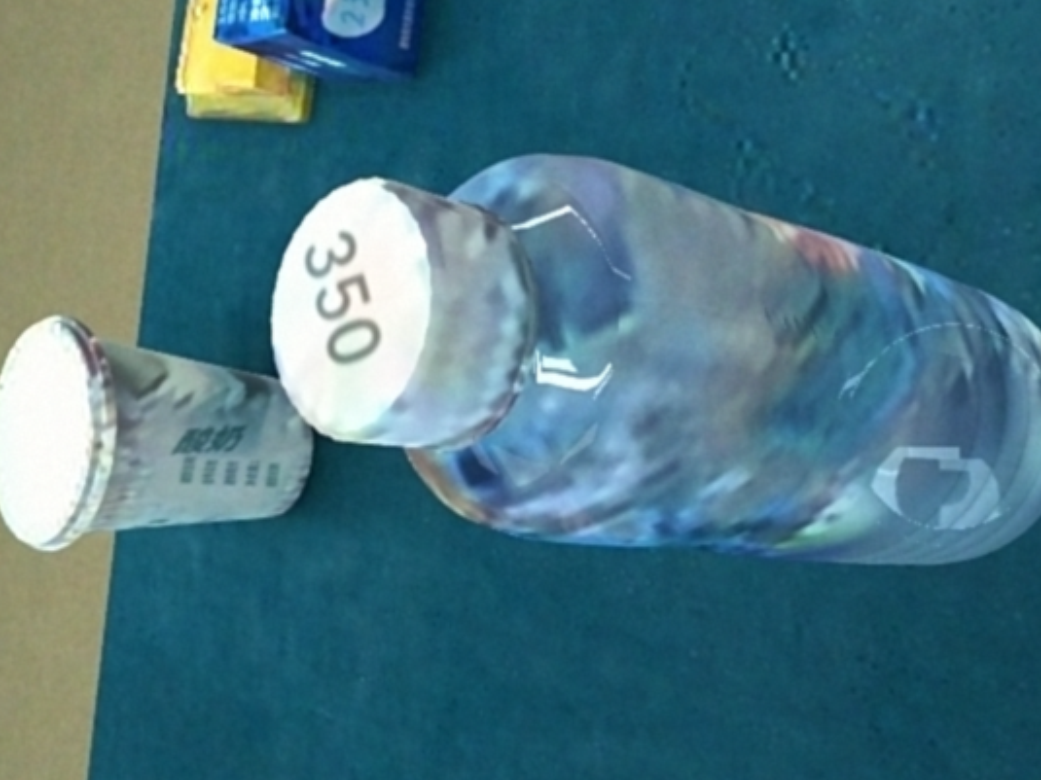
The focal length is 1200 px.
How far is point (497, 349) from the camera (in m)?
0.145
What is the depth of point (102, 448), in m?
0.372
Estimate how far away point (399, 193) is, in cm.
14.3
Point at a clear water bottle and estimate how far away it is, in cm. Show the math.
Position in the image: (907, 390)
Endpoints: (719, 552), (779, 220)
Span in the image = √((779 − 719)² + (552 − 220)²) = 337 px
Real span ≈ 5.5 cm
Depth = focal length × real span ÷ span in the image = 1200 × 5.5 ÷ 337 = 19.6 cm
